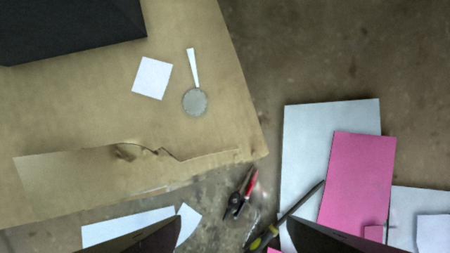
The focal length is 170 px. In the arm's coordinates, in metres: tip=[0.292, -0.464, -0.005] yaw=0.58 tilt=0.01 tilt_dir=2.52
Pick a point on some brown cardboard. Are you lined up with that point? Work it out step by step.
Brown cardboard: at (116, 138)
Spot straight below the gripper: (230, 177)
Offset right in the picture ≈ -0.116 m
Offset up in the picture ≈ 0.053 m
Picture right, in the arm's axes = (cos(yaw), sin(yaw)) = (cos(0.58), sin(0.58)) = (0.836, 0.548)
Picture up, in the arm's axes = (-sin(yaw), cos(yaw)) = (-0.548, 0.836)
Move = offset right · picture right + offset up · picture up = -0.116 · (0.836, 0.548) + 0.053 · (-0.548, 0.836) = (-0.126, -0.019) m
Target = tip + move = (0.292, -0.464) + (-0.126, -0.019) = (0.166, -0.483) m
Length of the move = √((-0.126)² + (-0.019)²) = 0.127 m
Lined up (within 0.02 m)? 0.127 ≥ 0.02, so no
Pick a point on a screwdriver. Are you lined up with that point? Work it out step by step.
Screwdriver: at (271, 230)
Spot straight below the gripper: (230, 177)
Offset right in the picture ≈ 0.046 m
Offset up in the picture ≈ -0.057 m
Picture right, in the arm's axes = (cos(yaw), sin(yaw)) = (cos(0.58), sin(0.58)) = (0.836, 0.548)
Picture up, in the arm's axes = (-sin(yaw), cos(yaw)) = (-0.548, 0.836)
Move = offset right · picture right + offset up · picture up = 0.046 · (0.836, 0.548) + (-0.057) · (-0.548, 0.836) = (0.070, -0.022) m
Target = tip + move = (0.292, -0.464) + (0.070, -0.022) = (0.362, -0.486) m
Length of the move = √(0.070² + (-0.022)²) = 0.073 m
Lined up (within 0.02 m)? 0.073 ≥ 0.02, so no
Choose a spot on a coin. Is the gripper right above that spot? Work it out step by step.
Coin: at (192, 101)
Spot straight below the gripper: (230, 177)
Offset right in the picture ≈ -0.038 m
Offset up in the picture ≈ 0.090 m
Picture right, in the arm's axes = (cos(yaw), sin(yaw)) = (cos(0.58), sin(0.58)) = (0.836, 0.548)
Picture up, in the arm's axes = (-sin(yaw), cos(yaw)) = (-0.548, 0.836)
Move = offset right · picture right + offset up · picture up = -0.038 · (0.836, 0.548) + 0.090 · (-0.548, 0.836) = (-0.081, 0.054) m
Target = tip + move = (0.292, -0.464) + (-0.081, 0.054) = (0.211, -0.410) m
Length of the move = √((-0.081)² + 0.054²) = 0.097 m
Lined up (within 0.02 m)? 0.097 ≥ 0.02, so no
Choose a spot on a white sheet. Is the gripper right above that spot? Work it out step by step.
White sheet: at (352, 116)
Spot straight below the gripper: (230, 177)
Offset right in the picture ≈ 0.140 m
Offset up in the picture ≈ 0.075 m
Picture right, in the arm's axes = (cos(yaw), sin(yaw)) = (cos(0.58), sin(0.58)) = (0.836, 0.548)
Picture up, in the arm's axes = (-sin(yaw), cos(yaw)) = (-0.548, 0.836)
Move = offset right · picture right + offset up · picture up = 0.140 · (0.836, 0.548) + 0.075 · (-0.548, 0.836) = (0.076, 0.139) m
Target = tip + move = (0.292, -0.464) + (0.076, 0.139) = (0.368, -0.325) m
Length of the move = √(0.076² + 0.139²) = 0.158 m
Lined up (within 0.02 m)? 0.158 ≥ 0.02, so no
